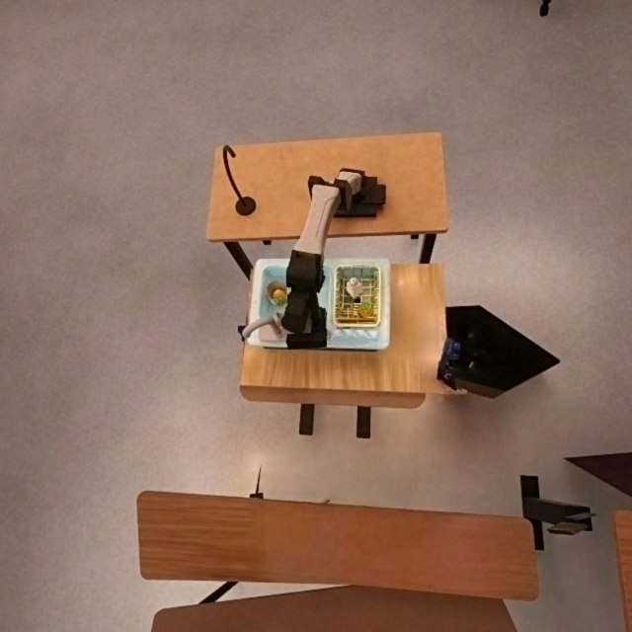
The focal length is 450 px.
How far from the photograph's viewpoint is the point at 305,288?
1.008 meters

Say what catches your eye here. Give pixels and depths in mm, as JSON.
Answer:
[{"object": "yellow dish rack", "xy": [346, 322], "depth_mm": 1285}]

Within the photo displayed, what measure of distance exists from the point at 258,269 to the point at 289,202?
321 millimetres

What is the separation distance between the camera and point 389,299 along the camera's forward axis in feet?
4.118

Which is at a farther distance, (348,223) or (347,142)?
(347,142)

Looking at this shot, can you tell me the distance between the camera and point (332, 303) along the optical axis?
1.273 metres

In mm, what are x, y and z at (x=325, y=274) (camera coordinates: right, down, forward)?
(28, -126, 1350)

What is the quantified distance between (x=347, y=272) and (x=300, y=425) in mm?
822

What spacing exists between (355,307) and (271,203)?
498mm

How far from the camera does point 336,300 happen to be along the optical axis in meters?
1.269

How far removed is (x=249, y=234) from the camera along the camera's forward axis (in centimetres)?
150.8

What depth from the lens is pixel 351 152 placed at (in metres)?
1.561

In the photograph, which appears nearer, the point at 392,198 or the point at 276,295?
the point at 276,295

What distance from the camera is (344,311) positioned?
1.293 meters

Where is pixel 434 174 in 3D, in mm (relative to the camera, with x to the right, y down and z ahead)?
(394, -469, 1492)

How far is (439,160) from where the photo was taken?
1.506m

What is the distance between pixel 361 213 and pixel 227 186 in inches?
19.40
